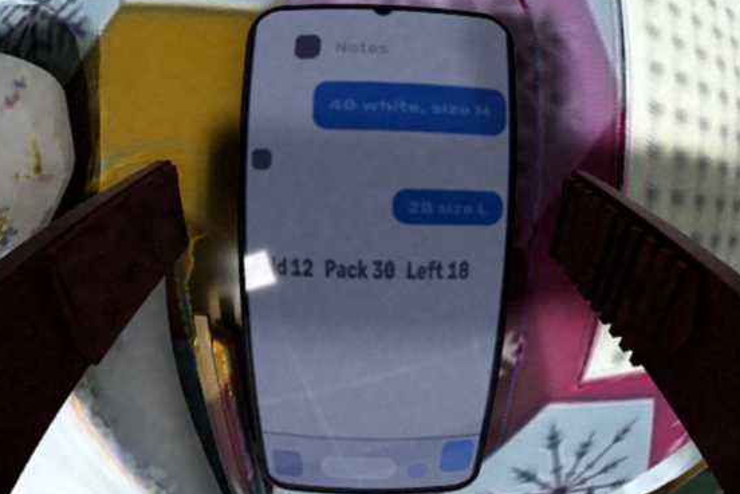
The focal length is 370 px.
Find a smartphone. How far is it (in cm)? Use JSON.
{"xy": [358, 393], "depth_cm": 9.1}
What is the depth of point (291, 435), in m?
0.09
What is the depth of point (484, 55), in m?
0.09
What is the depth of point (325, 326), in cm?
9.0
